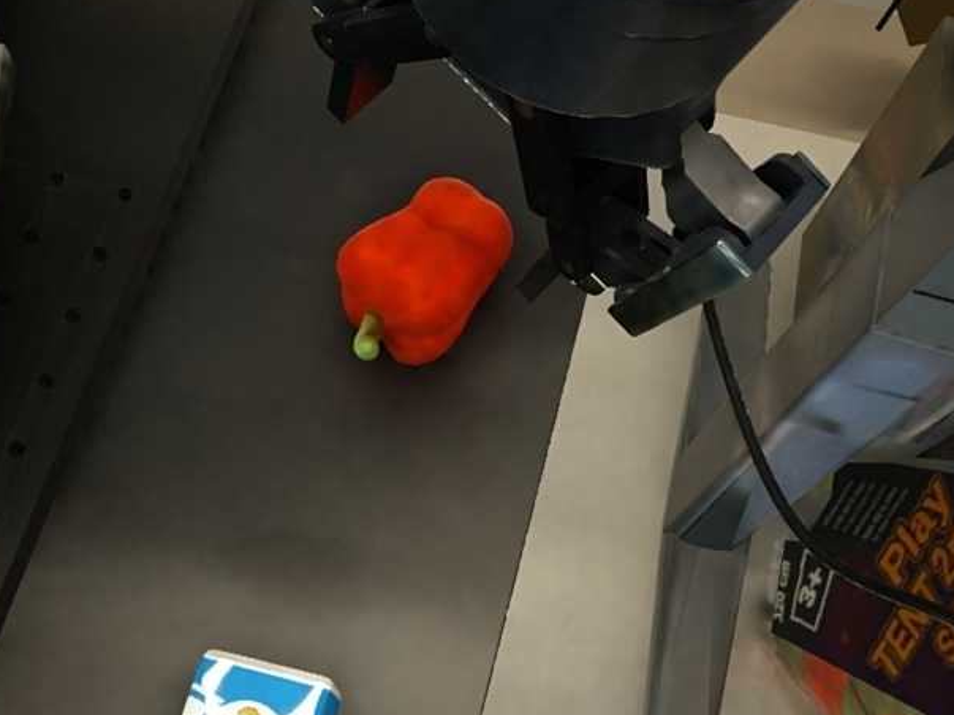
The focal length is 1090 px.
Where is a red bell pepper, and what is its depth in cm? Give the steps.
Location: (396, 274)
Edges: (356, 352), (475, 190)
Span in pixels = √((475 − 356)² + (352 − 190)²) = 201 px
Real span ≈ 7.3 cm
Distance = focal length × real span ÷ span in pixels = 1090 × 7.3 ÷ 201 = 39.6 cm
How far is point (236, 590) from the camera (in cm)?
36.6
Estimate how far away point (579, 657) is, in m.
1.077
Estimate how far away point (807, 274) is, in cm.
119.9
